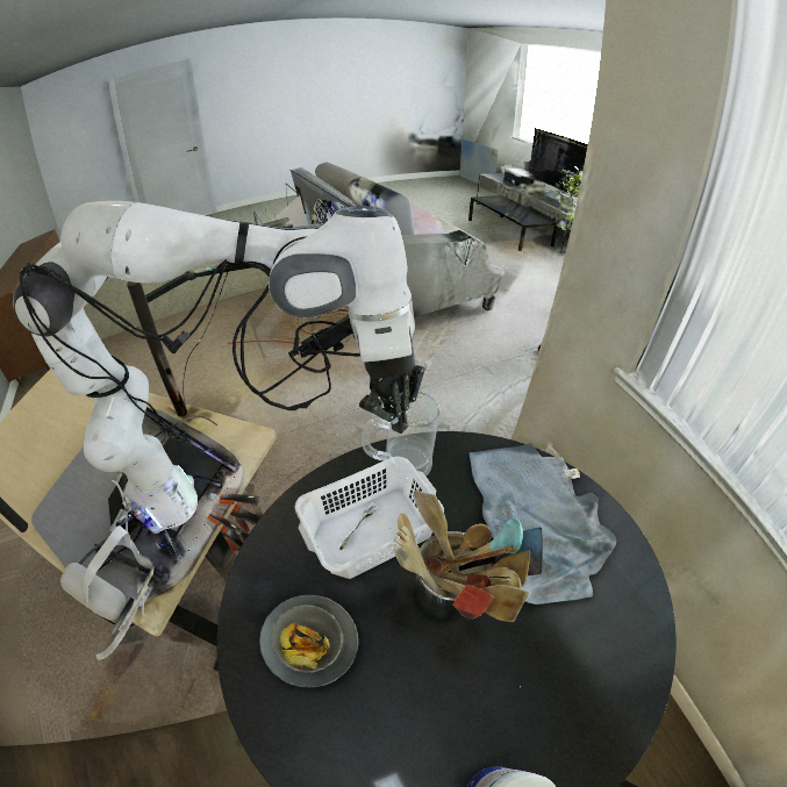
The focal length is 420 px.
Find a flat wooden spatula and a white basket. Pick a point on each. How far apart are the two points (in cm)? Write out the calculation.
Flat wooden spatula: at (503, 612), depth: about 57.1 cm
White basket: at (374, 541), depth: about 93.0 cm
Difference in the image plane: about 20.1 cm
Depth difference = 93.0 - 57.1 = 35.9 cm
Total distance = sqrt(difference in the image plane^2 + depth difference^2) = sqrt(20.1^2 + 35.9^2) = 41.1 cm
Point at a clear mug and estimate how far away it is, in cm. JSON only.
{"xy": [410, 444], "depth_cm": 70.5}
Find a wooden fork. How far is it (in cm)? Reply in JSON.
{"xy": [414, 563], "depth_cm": 67.1}
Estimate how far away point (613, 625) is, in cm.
75.1
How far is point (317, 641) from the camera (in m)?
0.758
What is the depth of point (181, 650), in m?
1.350
